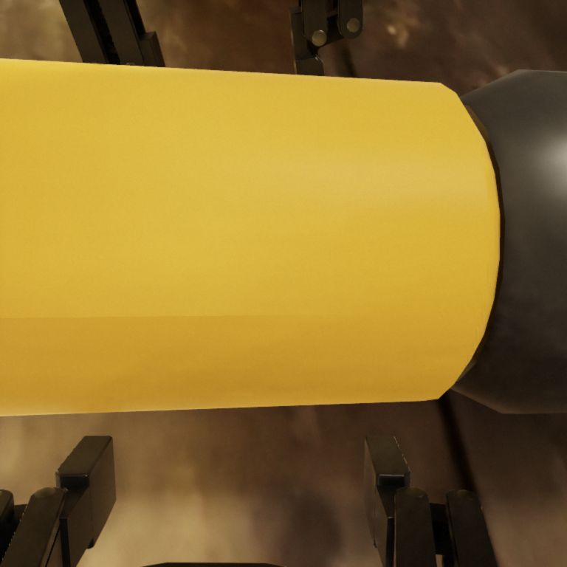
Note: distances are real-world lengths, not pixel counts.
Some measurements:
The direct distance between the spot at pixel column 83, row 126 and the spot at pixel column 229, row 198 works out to 3.0 cm.
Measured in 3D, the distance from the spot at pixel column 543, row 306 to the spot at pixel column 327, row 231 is 4.7 cm.
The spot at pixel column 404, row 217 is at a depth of 10.7 cm.
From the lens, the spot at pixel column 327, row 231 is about 10.5 cm away.
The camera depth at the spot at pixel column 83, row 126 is 10.4 cm.
